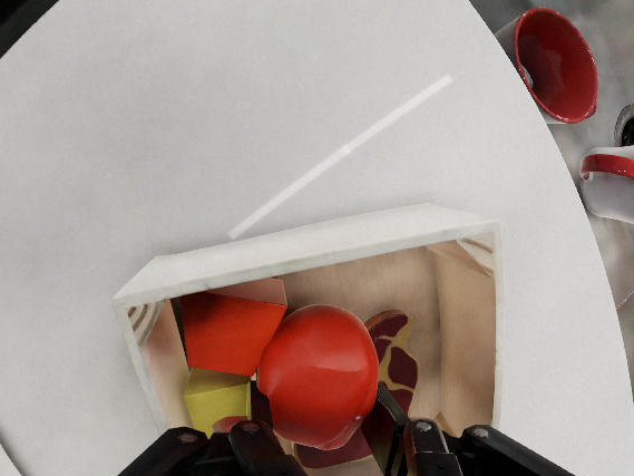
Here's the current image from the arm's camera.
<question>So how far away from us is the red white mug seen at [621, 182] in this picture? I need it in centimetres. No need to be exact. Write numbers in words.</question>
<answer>thirty-four centimetres</answer>
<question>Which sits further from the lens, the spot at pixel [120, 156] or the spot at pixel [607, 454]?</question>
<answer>the spot at pixel [607, 454]</answer>
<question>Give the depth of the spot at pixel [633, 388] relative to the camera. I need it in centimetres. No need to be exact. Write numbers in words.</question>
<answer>thirty-three centimetres</answer>
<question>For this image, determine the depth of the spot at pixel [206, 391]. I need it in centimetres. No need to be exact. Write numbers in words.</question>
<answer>sixteen centimetres</answer>
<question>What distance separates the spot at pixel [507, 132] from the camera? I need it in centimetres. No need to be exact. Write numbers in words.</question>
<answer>twenty centimetres</answer>
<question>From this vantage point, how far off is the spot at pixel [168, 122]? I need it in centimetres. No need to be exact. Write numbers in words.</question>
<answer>seventeen centimetres</answer>
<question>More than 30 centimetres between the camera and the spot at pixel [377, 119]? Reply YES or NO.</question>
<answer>NO</answer>
